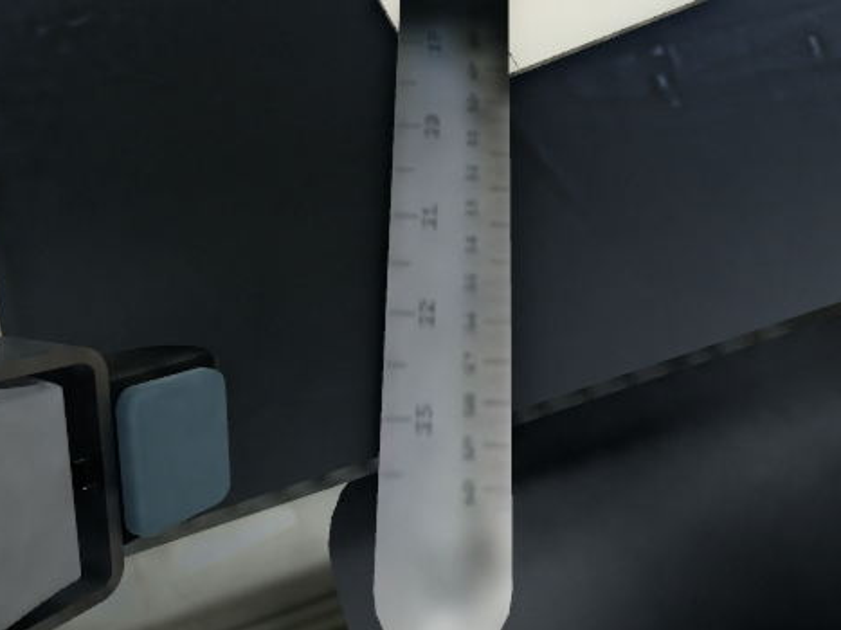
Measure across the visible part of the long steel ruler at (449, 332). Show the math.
Physical span ≈ 3.0 cm
Edge pixels: (385, 332), (511, 332)
Span in pixels = 511 − 385 = 126 px
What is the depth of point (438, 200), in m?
0.185
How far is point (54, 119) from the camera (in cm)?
18.7
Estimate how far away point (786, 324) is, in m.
0.197
